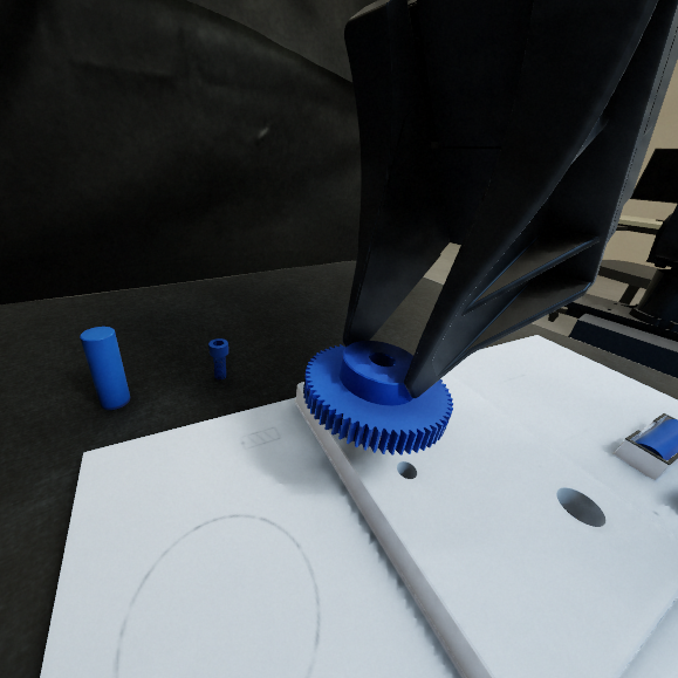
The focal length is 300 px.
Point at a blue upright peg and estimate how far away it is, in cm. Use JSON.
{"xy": [101, 348], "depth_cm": 16.5}
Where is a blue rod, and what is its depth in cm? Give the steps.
Position in the image: (676, 430)
Opposite edges: (656, 426), (675, 454)
Span in pixels = √((675 − 656)² + (454 − 426)²) = 34 px
Real span ≈ 1.9 cm
Distance = focal length × real span ÷ span in pixels = 300 × 1.9 ÷ 34 = 16.8 cm
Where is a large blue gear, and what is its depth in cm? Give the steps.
Position in the image: (372, 398)
Opposite edges: (305, 373), (448, 420)
Span in pixels = √((448 − 305)² + (420 − 373)²) = 151 px
Real span ≈ 5.8 cm
Distance = focal length × real span ÷ span in pixels = 300 × 5.8 ÷ 151 = 11.5 cm
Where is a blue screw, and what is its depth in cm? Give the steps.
Position in the image: (221, 346)
Opposite edges: (218, 338), (218, 379)
Span in pixels = 379 − 338 = 41 px
Real span ≈ 3.0 cm
Distance = focal length × real span ÷ span in pixels = 300 × 3.0 ÷ 41 = 22.0 cm
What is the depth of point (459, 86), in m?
0.101
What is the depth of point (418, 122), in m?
0.113
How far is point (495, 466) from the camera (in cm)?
14.5
